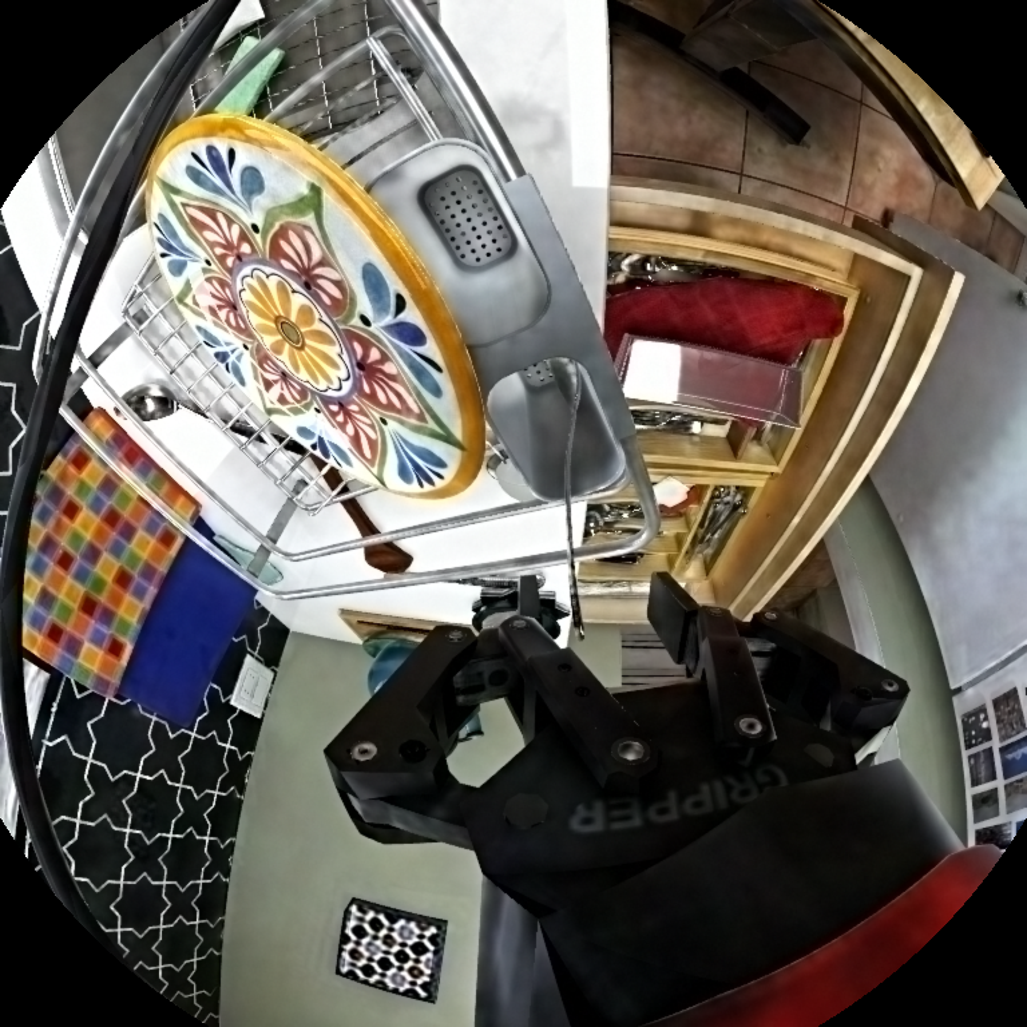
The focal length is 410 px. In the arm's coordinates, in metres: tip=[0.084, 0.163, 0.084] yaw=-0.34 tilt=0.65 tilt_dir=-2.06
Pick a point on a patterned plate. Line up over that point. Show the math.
Patterned plate: pixel (258, 277)
Going straight down, the gripper lands at: (586, 377)
Offset right in the picture ≈ -0.171 m
Offset up in the picture ≈ 0.103 m
Picture right, in the arm's axes = (cos(yaw), sin(yaw)) = (cos(-0.34), sin(-0.34)) = (0.943, -0.333)
Picture up, in the arm's axes = (-sin(yaw), cos(yaw)) = (0.333, 0.943)
Move = offset right × picture right + offset up × picture up = -0.171 × (0.943, -0.333) + 0.103 × (0.333, 0.943) = (-0.127, 0.154) m
Target = tip + move = (0.084, 0.163) + (-0.127, 0.154) = (-0.043, 0.317) m
Distance to move = √((-0.127)² + 0.154²) = 0.200 m
Already lined up (within 0.02 m)? 0.200 ≥ 0.02, so no
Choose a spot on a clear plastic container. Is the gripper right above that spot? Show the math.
Clear plastic container: pixel (641, 375)
Going straight down, the gripper lands at: (586, 377)
Offset right in the picture ≈ 0.067 m
Offset up in the picture ≈ -0.062 m
Picture right, in the arm's axes = (cos(yaw), sin(yaw)) = (cos(-0.34), sin(-0.34)) = (0.943, -0.333)
Picture up, in the arm's axes = (-sin(yaw), cos(yaw)) = (0.333, 0.943)
Move = offset right × picture right + offset up × picture up = 0.067 × (0.943, -0.333) + (-0.062) × (0.333, 0.943) = (0.043, -0.081) m
Target = tip + move = (0.084, 0.163) + (0.043, -0.081) = (0.127, 0.082) m
Distance to move = √(0.043² + (-0.081)²) = 0.092 m
Lined up (within 0.02 m)? 0.092 ≥ 0.02, so no
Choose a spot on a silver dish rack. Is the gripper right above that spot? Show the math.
Silver dish rack: pixel (511, 566)
Going straight down, the gripper lands at: (586, 377)
Offset right in the picture ≈ -0.040 m
Offset up in the picture ≈ -0.080 m
Picture right, in the arm's axes = (cos(yaw), sin(yaw)) = (cos(-0.34), sin(-0.34)) = (0.943, -0.333)
Picture up, in the arm's axes = (-sin(yaw), cos(yaw)) = (0.333, 0.943)
Move = offset right × picture right + offset up × picture up = -0.040 × (0.943, -0.333) + (-0.080) × (0.333, 0.943) = (-0.064, -0.062) m
Target = tip + move = (0.084, 0.163) + (-0.064, -0.062) = (0.020, 0.101) m
Distance to move = √((-0.064)² + (-0.062)²) = 0.089 m
Lined up (within 0.02 m)? 0.089 ≥ 0.02, so no
